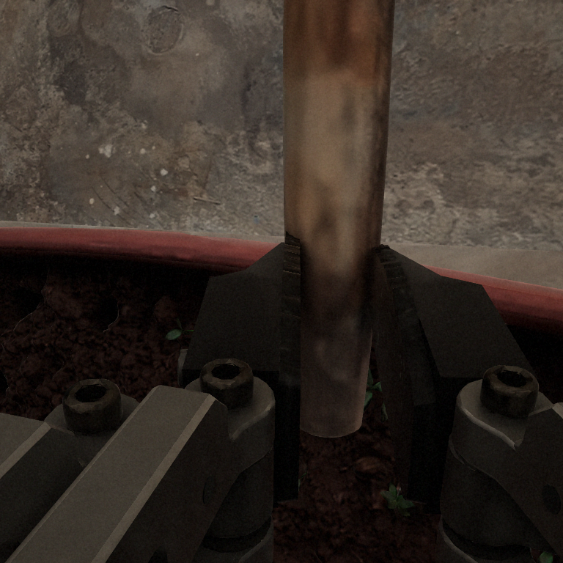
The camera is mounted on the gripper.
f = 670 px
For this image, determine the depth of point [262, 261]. 0.112 m
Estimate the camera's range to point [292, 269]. 0.102 m
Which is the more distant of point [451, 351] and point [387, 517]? point [387, 517]
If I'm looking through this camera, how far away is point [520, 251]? 0.406 m
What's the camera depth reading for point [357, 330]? 0.126 m
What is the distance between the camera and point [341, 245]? 0.121 m
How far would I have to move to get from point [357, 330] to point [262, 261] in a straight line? 0.026 m
